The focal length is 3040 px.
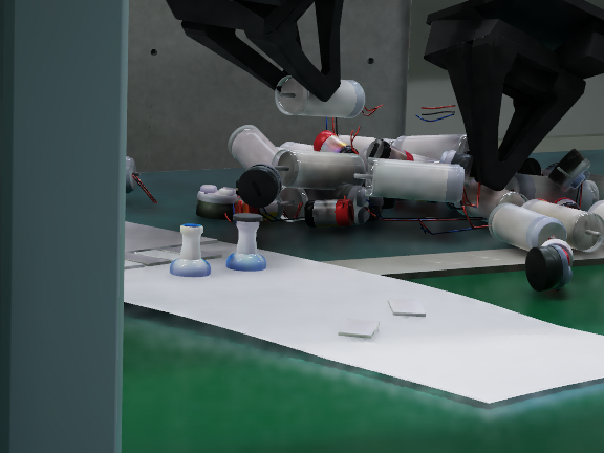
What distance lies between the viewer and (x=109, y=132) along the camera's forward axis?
2.922 feet

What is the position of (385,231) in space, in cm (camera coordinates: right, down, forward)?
(4.5, 0.3, 163.5)

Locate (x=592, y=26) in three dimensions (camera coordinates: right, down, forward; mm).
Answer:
(158, -109, 1654)

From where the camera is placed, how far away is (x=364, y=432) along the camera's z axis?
1181 mm

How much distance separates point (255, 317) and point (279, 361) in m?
0.067

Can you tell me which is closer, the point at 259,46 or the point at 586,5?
the point at 259,46

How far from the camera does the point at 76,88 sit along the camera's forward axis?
2.895 ft

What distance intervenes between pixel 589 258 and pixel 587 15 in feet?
0.503

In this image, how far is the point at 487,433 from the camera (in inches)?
46.75

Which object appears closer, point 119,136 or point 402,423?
point 119,136

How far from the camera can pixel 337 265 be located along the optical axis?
1.519 metres

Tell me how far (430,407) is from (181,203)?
49.0 cm

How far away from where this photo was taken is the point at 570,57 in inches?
65.37

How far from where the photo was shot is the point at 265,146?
5.512ft

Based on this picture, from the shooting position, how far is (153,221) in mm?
1633

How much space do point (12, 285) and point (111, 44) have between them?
2.99 inches

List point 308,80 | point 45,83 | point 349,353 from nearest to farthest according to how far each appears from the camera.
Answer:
point 45,83, point 349,353, point 308,80
